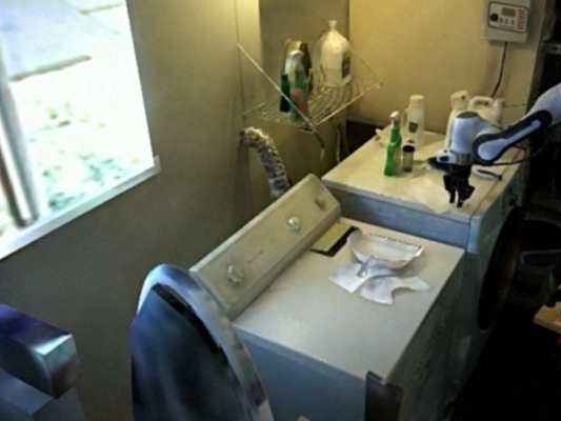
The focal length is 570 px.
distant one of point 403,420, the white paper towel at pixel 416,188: The white paper towel at pixel 416,188.
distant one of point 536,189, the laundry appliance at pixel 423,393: Point 536,189.
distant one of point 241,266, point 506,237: Point 506,237.
